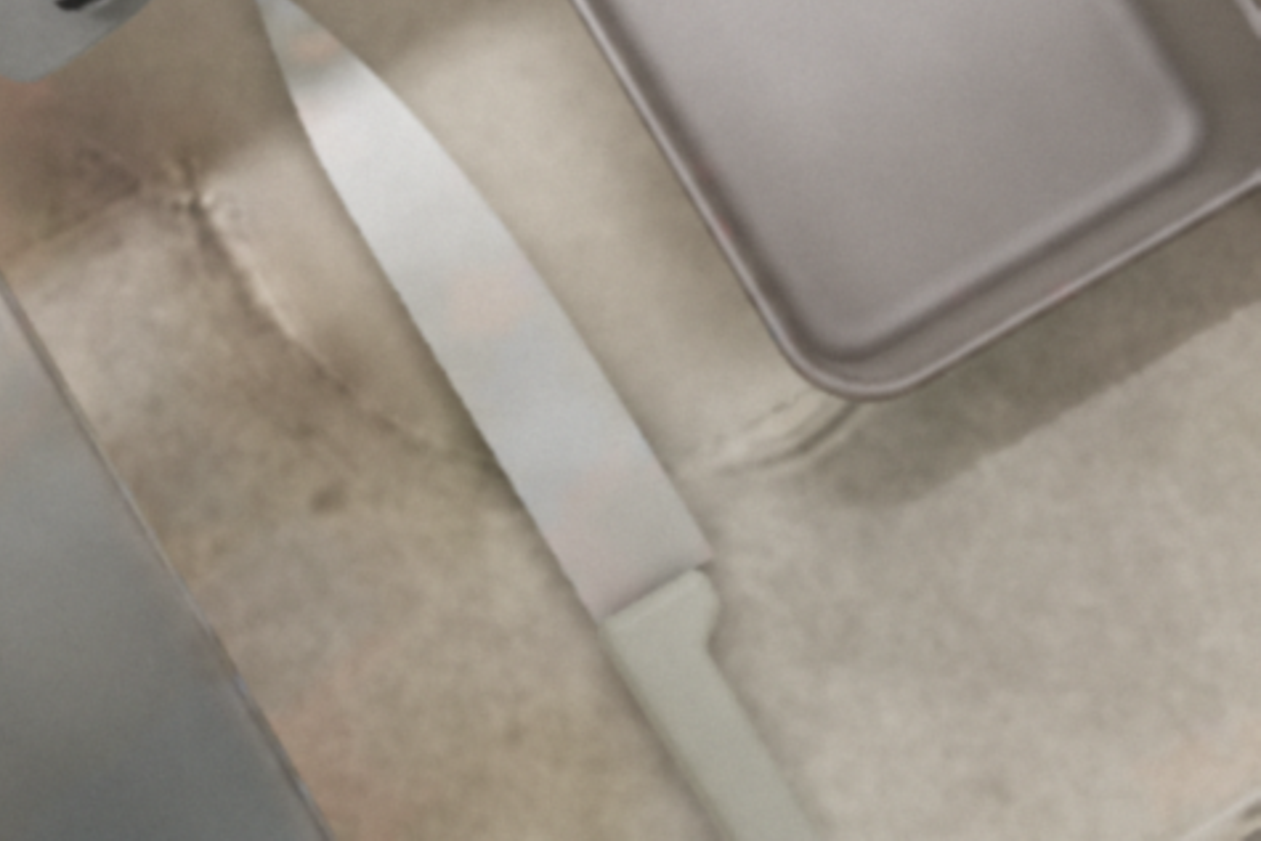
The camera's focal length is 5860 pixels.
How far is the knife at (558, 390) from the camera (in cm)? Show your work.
Physical size ≈ 4.1 cm
Opposite edges: (483, 435), (599, 367)
Apparent size = sqrt((599 - 483)^2 + (435 - 367)^2) = 134 px
Depth = focal length * physical size / apparent size = 5860 * 4.1 / 134 = 179.3 cm
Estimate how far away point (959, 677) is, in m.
1.769
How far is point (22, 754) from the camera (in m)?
1.445
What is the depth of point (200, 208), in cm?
178.0
